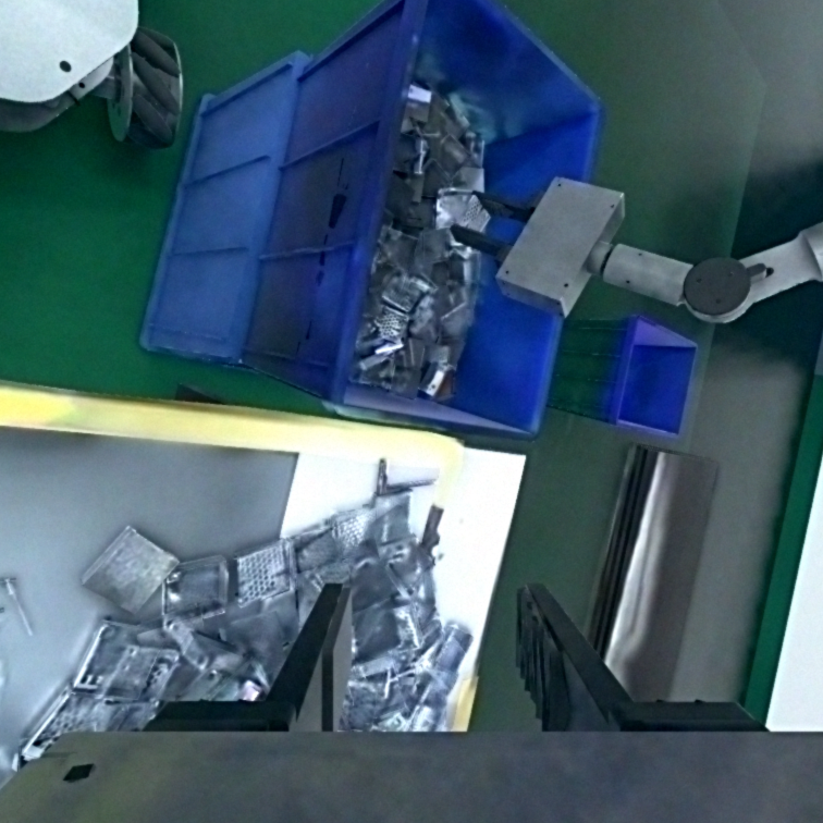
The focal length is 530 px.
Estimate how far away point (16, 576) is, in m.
0.330
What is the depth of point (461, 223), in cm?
65.7
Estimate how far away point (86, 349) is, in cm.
99.7
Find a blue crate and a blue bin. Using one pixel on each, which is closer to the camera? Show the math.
Blue crate: pixel (256, 123), depth ≈ 85.5 cm
Blue bin: pixel (609, 364), depth ≈ 172.4 cm
Comparison: 85.5 < 172.4
Closer to the camera: blue crate
